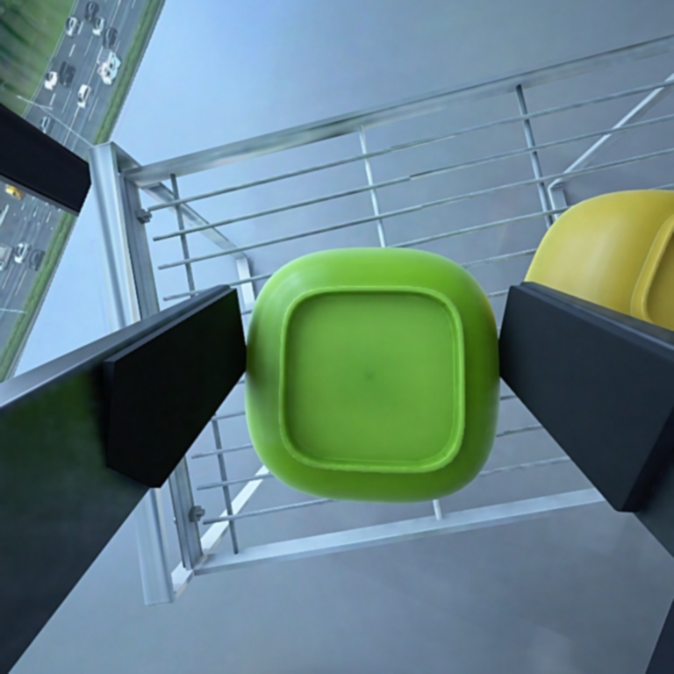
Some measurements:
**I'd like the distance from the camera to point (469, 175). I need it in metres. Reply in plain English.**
0.296 metres or so.

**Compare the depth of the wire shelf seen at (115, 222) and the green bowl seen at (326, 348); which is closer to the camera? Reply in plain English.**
The green bowl is the nearer one.

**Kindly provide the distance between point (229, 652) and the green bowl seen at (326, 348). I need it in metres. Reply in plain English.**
About 0.396 metres apart.

